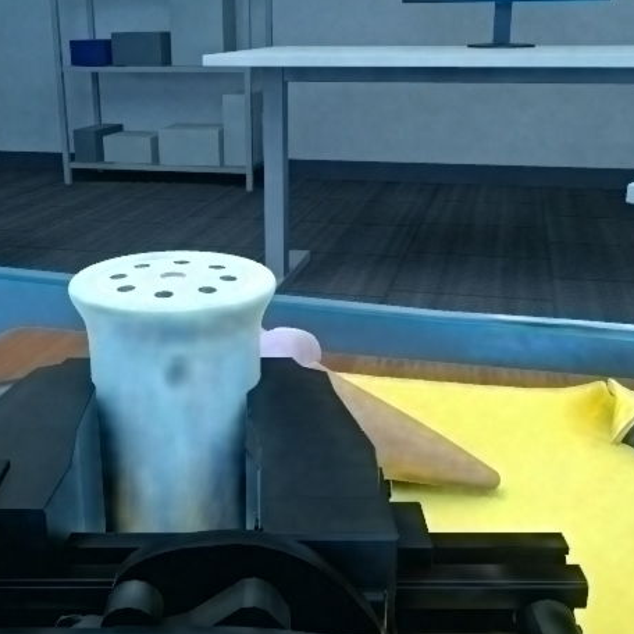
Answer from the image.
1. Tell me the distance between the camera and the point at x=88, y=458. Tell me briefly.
Roughly 11.9 cm.
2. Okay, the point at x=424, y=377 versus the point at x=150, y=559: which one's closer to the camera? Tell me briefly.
It looks like the point at x=150, y=559 is nearer.
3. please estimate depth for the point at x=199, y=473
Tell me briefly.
About 12.4 cm.
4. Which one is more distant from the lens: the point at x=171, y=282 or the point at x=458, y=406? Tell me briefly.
Looks like the point at x=458, y=406.
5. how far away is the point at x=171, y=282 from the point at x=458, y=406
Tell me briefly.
Looks like 17.4 cm.
